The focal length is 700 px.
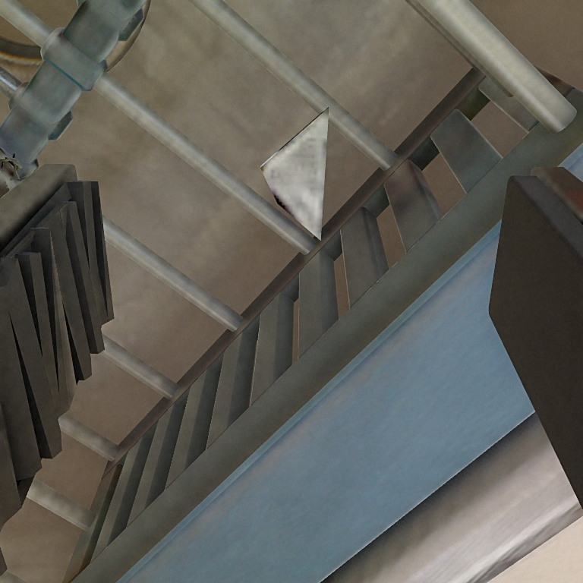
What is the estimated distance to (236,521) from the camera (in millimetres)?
158

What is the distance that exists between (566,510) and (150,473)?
0.12 m

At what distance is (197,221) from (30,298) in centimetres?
26.4

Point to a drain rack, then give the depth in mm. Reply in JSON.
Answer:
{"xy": [294, 452], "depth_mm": 149}

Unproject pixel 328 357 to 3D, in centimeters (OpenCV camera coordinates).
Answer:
(0.8, 1.4, 15.2)

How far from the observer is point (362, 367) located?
13.9cm

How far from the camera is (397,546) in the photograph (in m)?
0.16

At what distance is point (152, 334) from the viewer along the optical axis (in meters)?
0.34

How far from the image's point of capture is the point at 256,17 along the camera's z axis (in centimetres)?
28.6

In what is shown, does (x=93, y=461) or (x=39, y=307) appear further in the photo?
(x=93, y=461)

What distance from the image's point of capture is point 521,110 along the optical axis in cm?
15.0

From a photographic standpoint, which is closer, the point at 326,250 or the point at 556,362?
the point at 556,362

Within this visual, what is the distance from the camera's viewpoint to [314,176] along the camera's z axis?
0.662ft

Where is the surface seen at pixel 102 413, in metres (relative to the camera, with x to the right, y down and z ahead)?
(-0.087, 0.056, 0.322)

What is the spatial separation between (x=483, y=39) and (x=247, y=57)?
7.35 inches

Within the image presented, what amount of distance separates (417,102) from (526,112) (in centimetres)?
13.1

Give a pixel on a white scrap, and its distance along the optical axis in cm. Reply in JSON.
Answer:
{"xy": [305, 198], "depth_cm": 20.5}

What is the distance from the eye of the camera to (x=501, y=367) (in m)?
0.14
